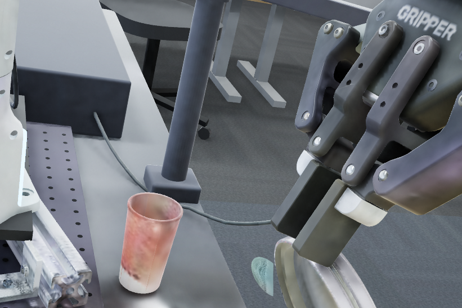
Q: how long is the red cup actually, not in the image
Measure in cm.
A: About 10.1 cm
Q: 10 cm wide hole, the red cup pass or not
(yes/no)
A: Yes
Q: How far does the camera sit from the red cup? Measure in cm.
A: About 68.5 cm
